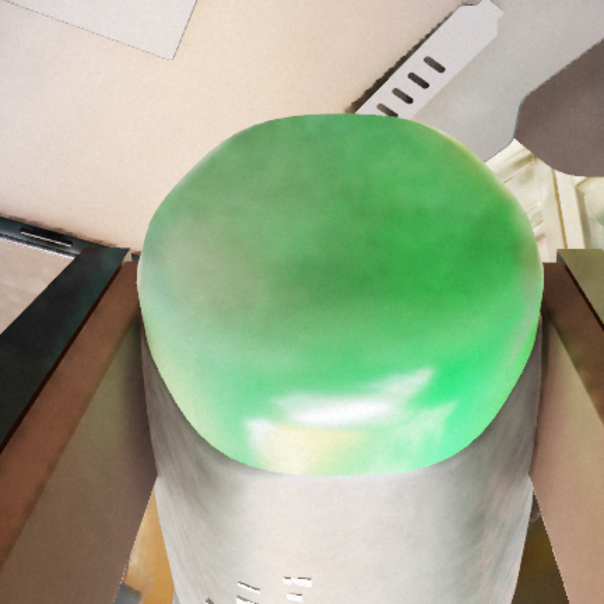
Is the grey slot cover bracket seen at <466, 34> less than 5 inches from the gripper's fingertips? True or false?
False.
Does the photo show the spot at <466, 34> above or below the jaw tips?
Above.
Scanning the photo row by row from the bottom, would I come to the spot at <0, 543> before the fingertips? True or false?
True.
